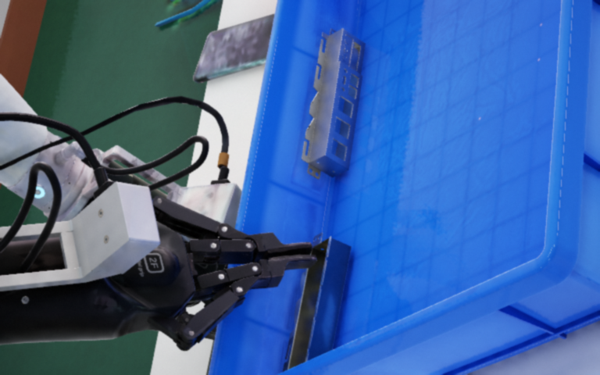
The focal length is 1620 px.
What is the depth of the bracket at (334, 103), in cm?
126.8
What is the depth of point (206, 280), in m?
1.150
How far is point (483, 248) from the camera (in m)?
1.075
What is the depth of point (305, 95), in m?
1.296
